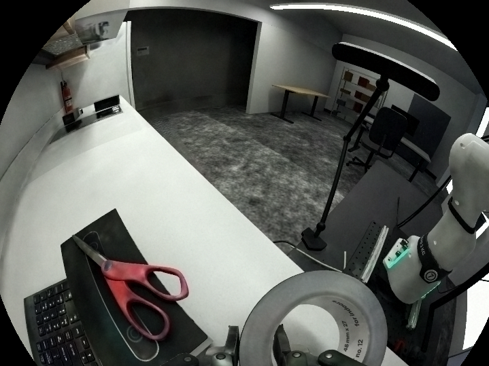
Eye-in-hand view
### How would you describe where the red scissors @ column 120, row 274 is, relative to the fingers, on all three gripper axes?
Shift 5.0 in to the left, 1.6 in up and 0.3 in forward.

